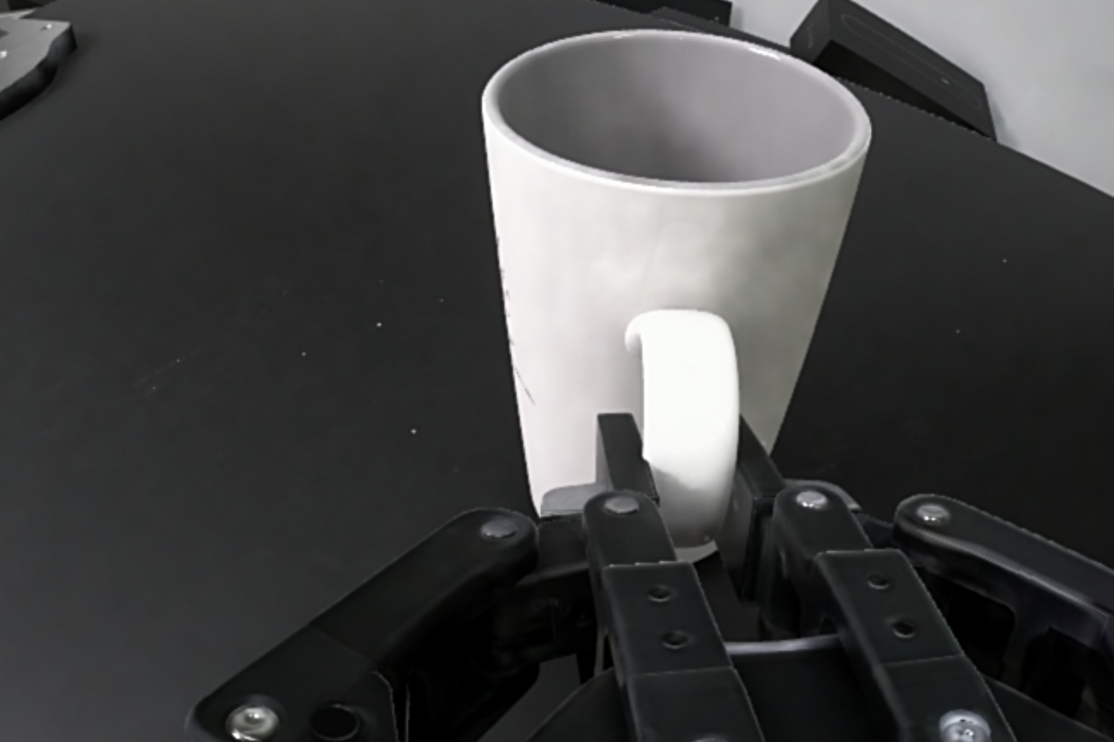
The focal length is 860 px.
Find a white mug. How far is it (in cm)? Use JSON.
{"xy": [705, 162], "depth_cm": 22.4}
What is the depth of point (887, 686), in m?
0.079
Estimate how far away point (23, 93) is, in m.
0.467
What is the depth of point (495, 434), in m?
0.282
